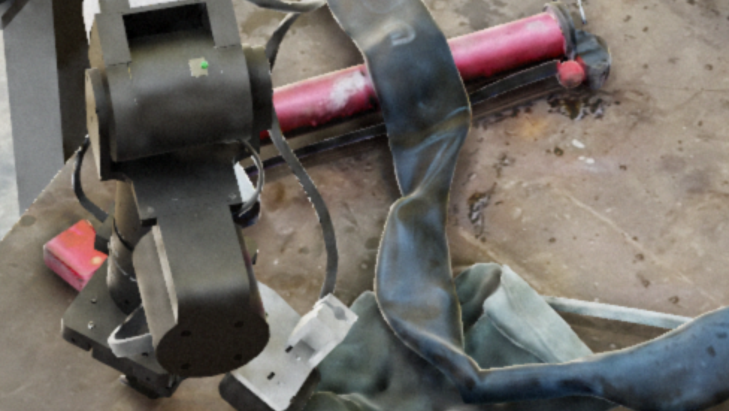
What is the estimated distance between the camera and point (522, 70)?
175.6cm

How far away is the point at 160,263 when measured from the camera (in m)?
1.393

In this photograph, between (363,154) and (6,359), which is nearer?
(6,359)

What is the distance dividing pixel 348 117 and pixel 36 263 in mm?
206

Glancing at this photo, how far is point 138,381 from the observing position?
1.503 meters

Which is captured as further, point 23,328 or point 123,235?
point 23,328

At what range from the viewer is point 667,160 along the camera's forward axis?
1724 millimetres

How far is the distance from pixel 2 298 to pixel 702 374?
39.9 centimetres

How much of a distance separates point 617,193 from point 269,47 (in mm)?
274

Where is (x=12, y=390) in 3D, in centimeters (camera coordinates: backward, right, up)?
(-159.4, -19.5, -10.2)

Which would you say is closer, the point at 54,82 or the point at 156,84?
the point at 156,84

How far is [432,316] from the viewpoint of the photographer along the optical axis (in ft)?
5.194

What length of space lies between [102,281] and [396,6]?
332 millimetres

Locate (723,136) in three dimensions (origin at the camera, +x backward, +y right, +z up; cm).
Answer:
(-173.9, 21.6, 4.1)

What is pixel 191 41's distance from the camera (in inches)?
54.04

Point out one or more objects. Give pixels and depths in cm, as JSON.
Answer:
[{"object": "black rubber inner tube", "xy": [422, 277], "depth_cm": 161.0}, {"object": "red hand pump", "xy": [481, 50], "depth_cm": 173.7}]

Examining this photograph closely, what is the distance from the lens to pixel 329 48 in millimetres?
1782

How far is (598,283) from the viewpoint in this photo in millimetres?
1658
